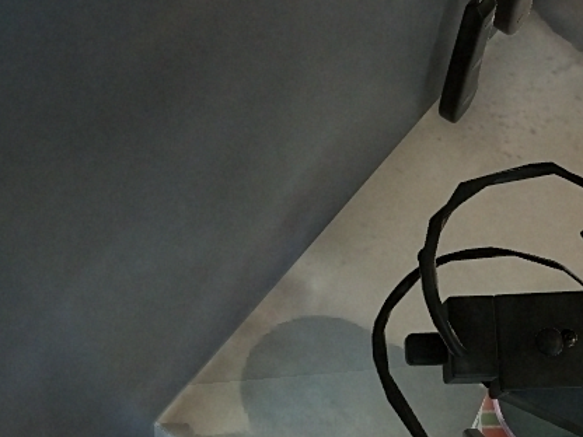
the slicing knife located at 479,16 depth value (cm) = 83
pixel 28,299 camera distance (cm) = 59
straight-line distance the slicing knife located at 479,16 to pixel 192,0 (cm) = 30
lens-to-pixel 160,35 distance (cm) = 55
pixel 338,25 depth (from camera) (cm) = 71
